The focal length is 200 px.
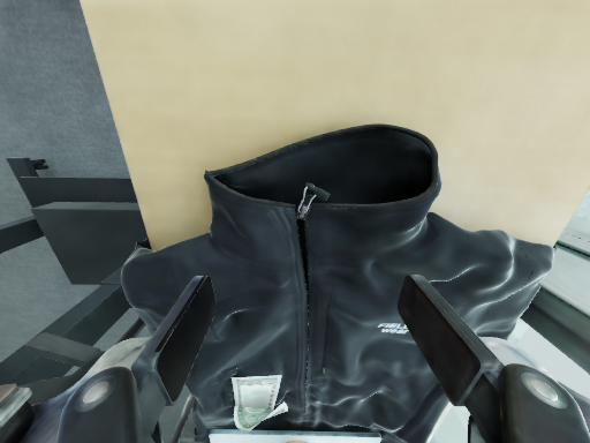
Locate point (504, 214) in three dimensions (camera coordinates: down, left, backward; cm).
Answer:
(-0.8, -22.6, -21.3)

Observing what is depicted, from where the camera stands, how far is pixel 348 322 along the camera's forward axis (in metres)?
0.227

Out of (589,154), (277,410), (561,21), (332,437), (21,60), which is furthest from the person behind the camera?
(21,60)

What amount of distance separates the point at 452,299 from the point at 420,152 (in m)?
0.175

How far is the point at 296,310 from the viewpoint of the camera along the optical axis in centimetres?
23.4

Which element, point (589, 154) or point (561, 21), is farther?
point (589, 154)

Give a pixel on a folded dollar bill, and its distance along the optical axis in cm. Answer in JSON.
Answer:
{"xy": [252, 390], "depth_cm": 28.6}

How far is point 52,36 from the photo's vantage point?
696 mm

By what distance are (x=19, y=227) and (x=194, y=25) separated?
1.170 m

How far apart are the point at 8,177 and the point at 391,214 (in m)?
1.563

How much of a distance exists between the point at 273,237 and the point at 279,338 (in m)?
0.161

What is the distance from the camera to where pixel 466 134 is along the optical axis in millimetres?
182

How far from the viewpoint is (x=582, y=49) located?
0.158 metres

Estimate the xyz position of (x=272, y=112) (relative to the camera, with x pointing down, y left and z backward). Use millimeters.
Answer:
(-97, 20, -175)

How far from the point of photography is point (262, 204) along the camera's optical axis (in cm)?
15.6

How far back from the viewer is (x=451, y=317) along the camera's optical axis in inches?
2.52

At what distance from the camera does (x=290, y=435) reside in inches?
13.38

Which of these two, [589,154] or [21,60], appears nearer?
[589,154]
